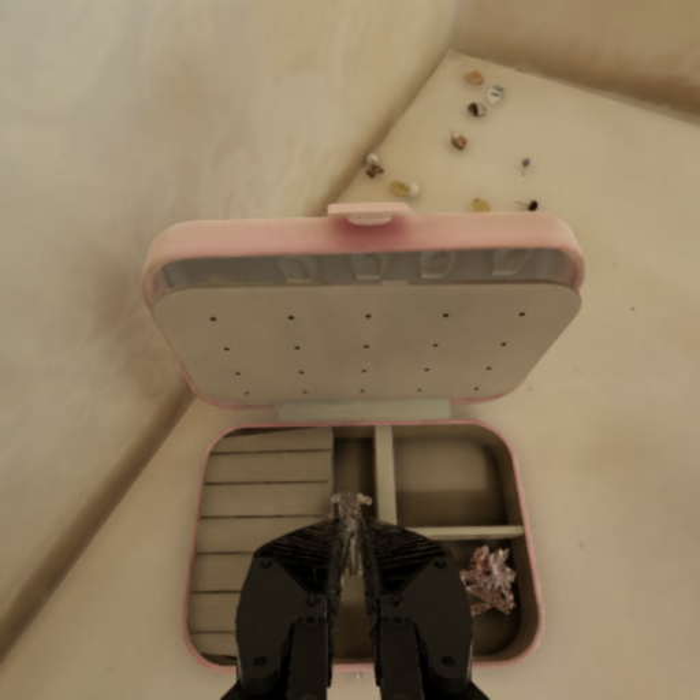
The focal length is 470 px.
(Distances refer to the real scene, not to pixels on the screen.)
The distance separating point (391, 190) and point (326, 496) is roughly 23.4 centimetres.
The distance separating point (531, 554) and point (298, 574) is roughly 12.7 centimetres.
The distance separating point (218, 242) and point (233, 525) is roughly 13.8 centimetres.
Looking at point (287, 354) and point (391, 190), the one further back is point (391, 190).
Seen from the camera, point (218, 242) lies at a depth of 15.5 centimetres.
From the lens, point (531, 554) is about 21.6 centimetres away.
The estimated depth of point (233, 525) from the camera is 22.4 centimetres.
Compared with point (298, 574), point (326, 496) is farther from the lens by 9.1 centimetres.
